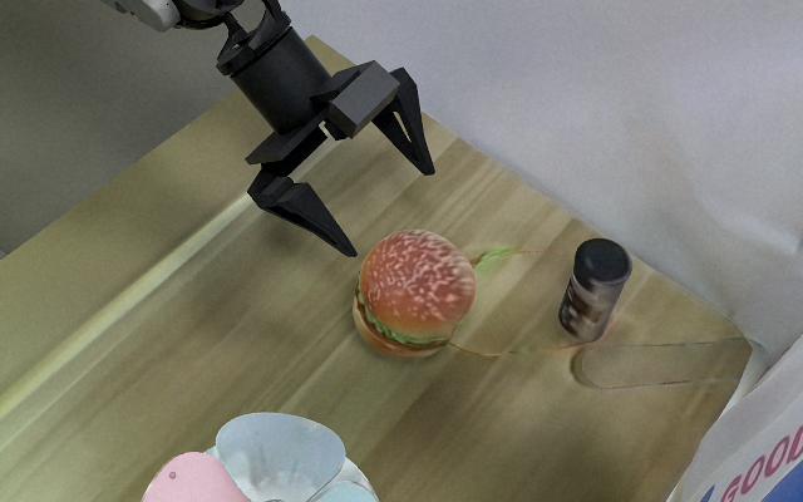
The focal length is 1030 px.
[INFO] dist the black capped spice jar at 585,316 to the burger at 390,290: 169mm
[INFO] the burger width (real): 93mm
